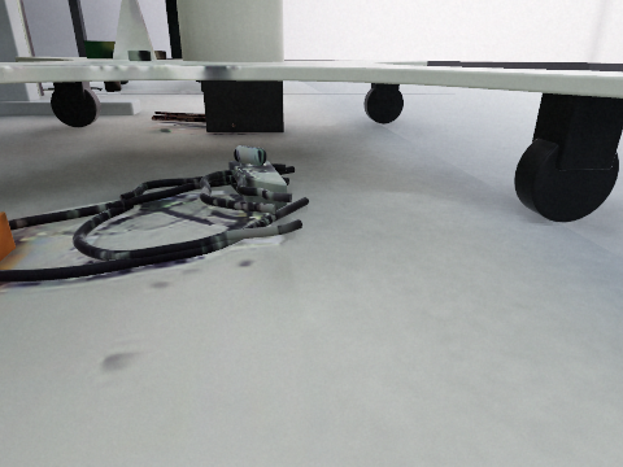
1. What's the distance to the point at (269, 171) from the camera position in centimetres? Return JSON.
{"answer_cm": 41.8}
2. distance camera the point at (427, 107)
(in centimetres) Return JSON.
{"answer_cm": 119.2}
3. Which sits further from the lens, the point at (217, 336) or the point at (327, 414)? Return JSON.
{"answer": "point at (217, 336)"}
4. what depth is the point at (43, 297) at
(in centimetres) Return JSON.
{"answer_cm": 25.5}
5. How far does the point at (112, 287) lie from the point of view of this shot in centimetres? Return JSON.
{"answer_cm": 26.7}
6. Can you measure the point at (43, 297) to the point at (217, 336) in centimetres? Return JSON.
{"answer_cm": 11.8}
